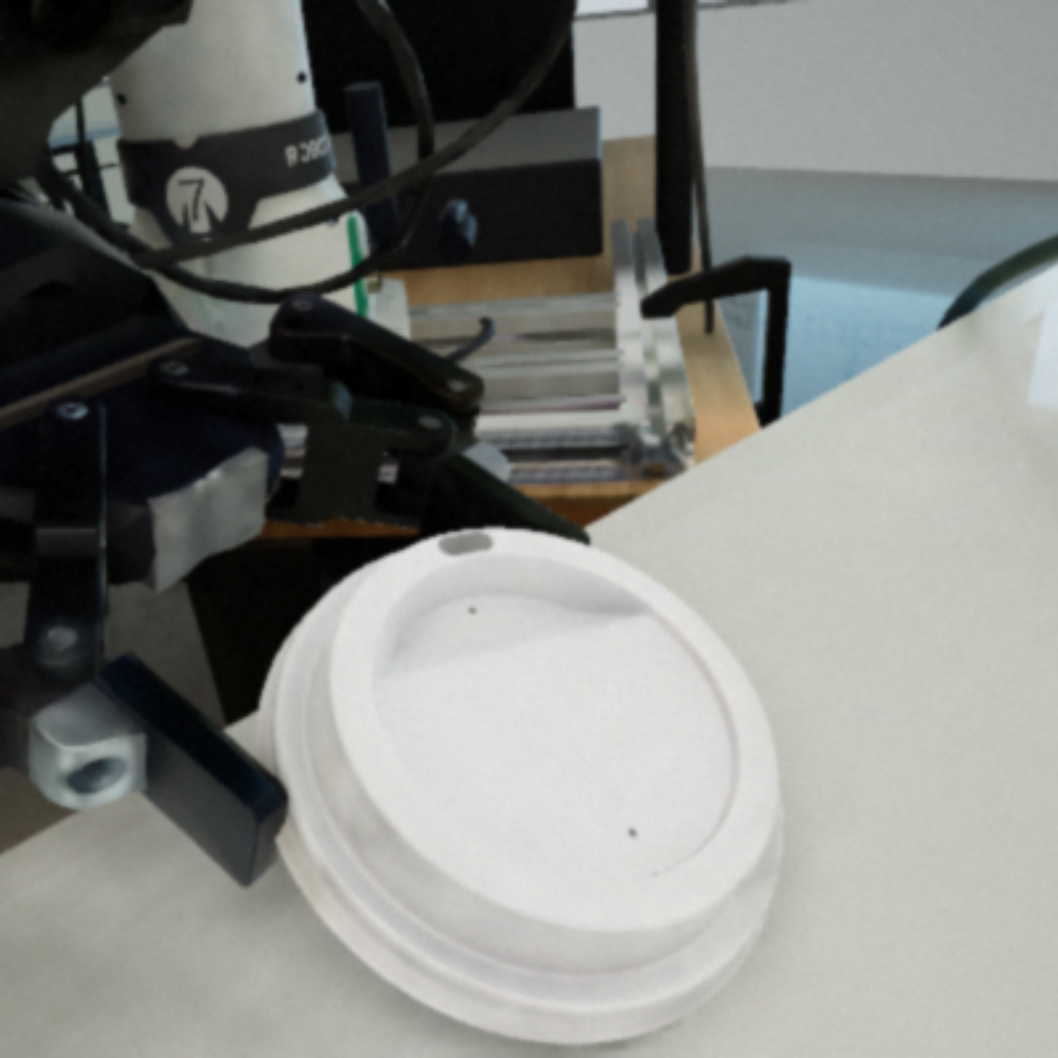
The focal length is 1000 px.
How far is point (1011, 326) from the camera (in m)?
0.39
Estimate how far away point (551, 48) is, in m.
0.32
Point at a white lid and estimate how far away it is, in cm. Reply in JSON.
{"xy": [546, 887], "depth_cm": 13.8}
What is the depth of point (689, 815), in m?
0.15
